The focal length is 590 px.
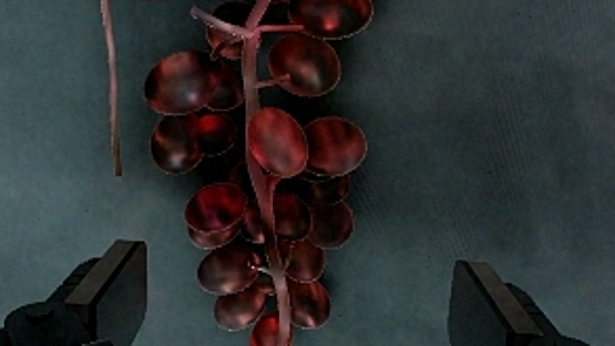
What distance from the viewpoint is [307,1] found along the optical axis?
15.6cm

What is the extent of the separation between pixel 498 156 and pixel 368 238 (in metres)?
0.052

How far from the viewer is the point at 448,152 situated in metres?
0.201

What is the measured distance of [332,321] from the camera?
234 millimetres

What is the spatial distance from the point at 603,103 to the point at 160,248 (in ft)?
0.517

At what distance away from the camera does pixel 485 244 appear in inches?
8.56

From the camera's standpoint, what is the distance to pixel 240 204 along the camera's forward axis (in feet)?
0.602

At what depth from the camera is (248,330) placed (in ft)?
0.773

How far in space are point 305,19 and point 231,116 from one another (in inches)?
1.94

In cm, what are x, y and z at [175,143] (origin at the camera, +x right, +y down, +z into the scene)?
(-4.1, -0.9, 17.8)

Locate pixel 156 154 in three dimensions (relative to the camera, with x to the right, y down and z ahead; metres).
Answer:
(-0.047, -0.006, 0.181)

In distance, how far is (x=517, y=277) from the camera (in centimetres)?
22.4

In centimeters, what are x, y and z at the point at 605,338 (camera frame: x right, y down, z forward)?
(11.2, 6.2, 23.7)

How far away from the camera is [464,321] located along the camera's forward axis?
0.460ft

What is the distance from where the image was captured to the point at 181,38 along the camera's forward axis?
0.182 metres
